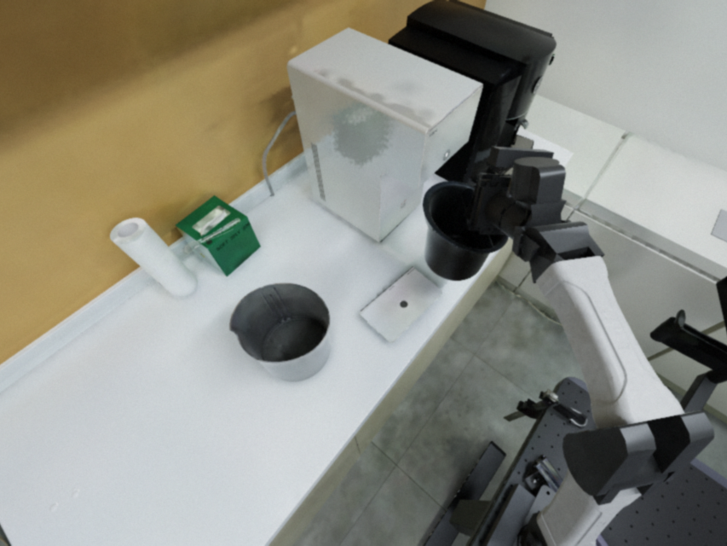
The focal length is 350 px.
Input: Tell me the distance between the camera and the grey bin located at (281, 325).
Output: Somewhere near 788 mm.
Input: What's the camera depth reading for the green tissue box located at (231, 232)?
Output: 801 mm.
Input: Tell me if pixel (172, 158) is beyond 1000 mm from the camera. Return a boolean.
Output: False
